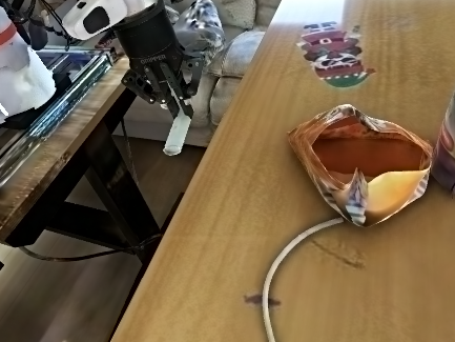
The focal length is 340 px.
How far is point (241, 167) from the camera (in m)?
0.350
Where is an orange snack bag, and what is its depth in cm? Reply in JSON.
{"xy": [377, 164], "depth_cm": 31.9}
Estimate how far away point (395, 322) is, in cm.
22.8
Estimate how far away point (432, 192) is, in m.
0.289
